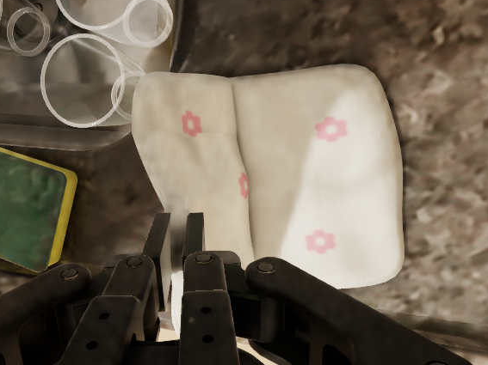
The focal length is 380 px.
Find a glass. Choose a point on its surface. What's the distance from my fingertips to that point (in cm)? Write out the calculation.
Where the fingertips would meet: at (181, 234), depth ~ 16.4 cm
Glass: at (75, 69), depth ~ 37.7 cm
Forward = object depth - fingertip depth = 37.7 - 16.4 = 21.3 cm
Right of the fingertips ~ -11.6 cm
Down from the fingertips ~ -12.4 cm
Total distance = sqrt(forward**2 + right**2 + down**2) = sqrt(21.3**2 + (-11.6)**2 + (-12.4)**2) = 27.2 cm
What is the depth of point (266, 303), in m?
0.108
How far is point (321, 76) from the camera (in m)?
0.246
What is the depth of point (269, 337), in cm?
11.1
